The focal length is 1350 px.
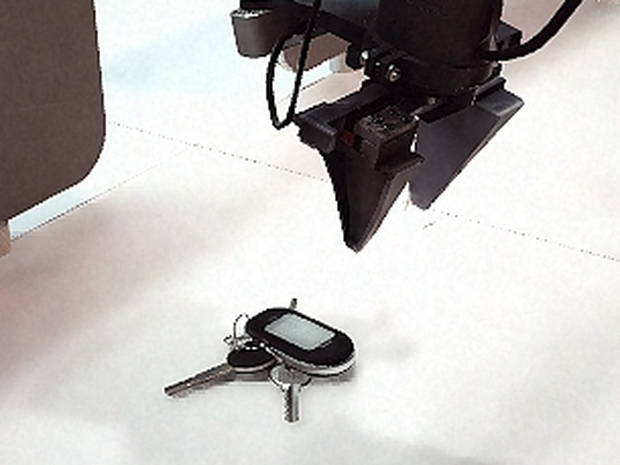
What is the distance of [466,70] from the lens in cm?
62.2

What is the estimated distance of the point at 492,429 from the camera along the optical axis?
67.8 cm

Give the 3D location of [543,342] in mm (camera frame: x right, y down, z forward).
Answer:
(131, 62, 752)

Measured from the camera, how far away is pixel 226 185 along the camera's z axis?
94.5 centimetres

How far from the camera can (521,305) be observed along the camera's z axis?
31.05 inches

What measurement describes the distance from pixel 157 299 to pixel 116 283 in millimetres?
33

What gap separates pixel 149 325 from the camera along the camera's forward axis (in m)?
0.777

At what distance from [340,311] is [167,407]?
13.1 centimetres

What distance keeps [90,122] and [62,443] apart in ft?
0.924

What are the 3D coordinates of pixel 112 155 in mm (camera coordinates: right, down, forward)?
(-143, -56, 995)

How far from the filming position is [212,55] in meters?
1.187

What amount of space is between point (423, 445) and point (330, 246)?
0.220 metres

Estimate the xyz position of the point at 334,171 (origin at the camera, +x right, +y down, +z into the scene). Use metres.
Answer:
(0.012, -0.030, 0.659)

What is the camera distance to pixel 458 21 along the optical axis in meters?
0.609

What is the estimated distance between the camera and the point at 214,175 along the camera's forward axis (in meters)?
0.961

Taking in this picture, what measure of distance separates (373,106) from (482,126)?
0.078m

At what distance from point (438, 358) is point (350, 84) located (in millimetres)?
429

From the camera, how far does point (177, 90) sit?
111.2cm
